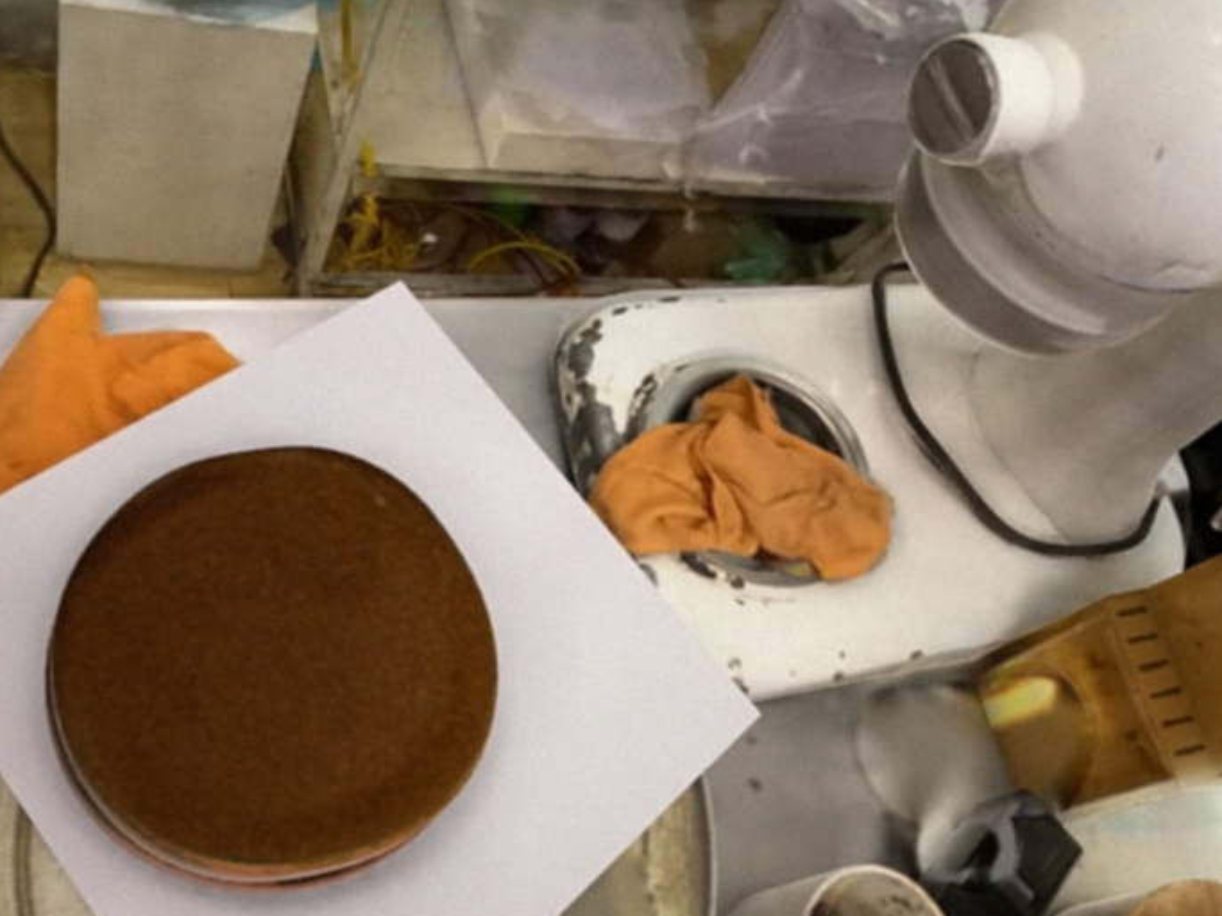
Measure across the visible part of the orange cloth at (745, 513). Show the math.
True size ≈ 12.0 cm
Edges: (646, 429), (819, 577)
Size in pixels = √((819 − 646)² + (577 − 429)²) = 228 px
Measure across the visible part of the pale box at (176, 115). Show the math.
True size ≈ 24.8 cm
Edges: (57, 115), (298, 115)
Size in pixels = 298 − 57 = 241 px
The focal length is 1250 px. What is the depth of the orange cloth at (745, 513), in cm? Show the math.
Distance from the camera = focal length × true size / size in pixels = 1250 × 12.0 / 228 = 65.8 cm
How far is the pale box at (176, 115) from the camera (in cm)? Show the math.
Distance from the camera = focal length × true size / size in pixels = 1250 × 24.8 / 241 = 128.6 cm
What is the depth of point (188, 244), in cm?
154.3
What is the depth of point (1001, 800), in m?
0.654
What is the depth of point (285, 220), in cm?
166.9
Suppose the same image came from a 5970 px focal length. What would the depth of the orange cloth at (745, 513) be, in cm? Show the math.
Distance from the camera = focal length × true size / size in pixels = 5970 × 12.0 / 228 = 314.2 cm
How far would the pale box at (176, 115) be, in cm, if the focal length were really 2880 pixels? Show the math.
Distance from the camera = focal length × true size / size in pixels = 2880 × 24.8 / 241 = 296.4 cm
